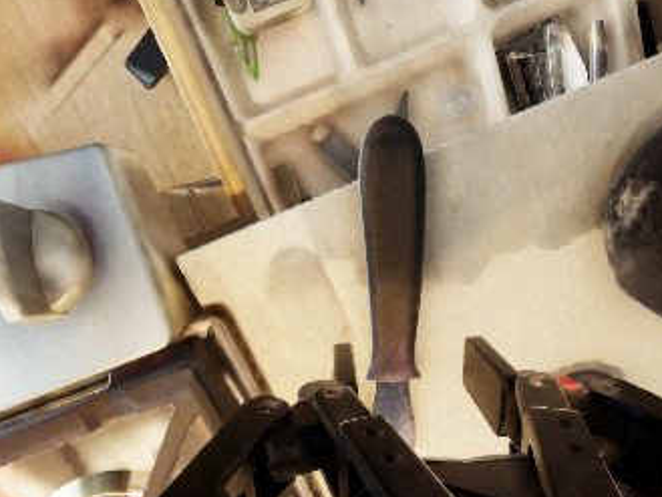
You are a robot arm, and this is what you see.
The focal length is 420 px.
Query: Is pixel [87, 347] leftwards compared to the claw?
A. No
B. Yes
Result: B. Yes
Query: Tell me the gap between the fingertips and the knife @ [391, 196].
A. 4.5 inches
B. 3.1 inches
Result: B. 3.1 inches
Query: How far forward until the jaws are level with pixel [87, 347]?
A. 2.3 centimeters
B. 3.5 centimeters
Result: B. 3.5 centimeters
